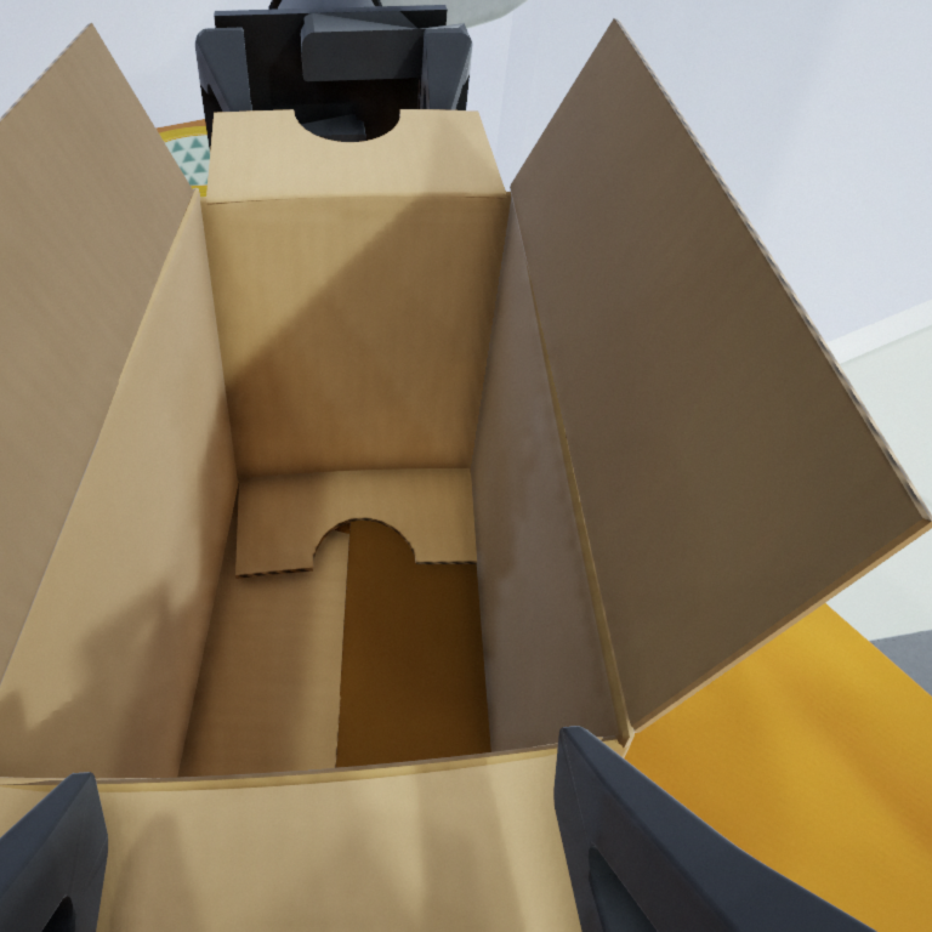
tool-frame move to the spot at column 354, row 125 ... right 0.7 inches, up 2.9 inches, forward 12.9 inches
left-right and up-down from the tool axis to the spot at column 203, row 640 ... left 1.8 inches, down 3.8 inches
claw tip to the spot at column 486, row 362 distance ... 9.3 inches
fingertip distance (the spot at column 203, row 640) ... 7.7 inches
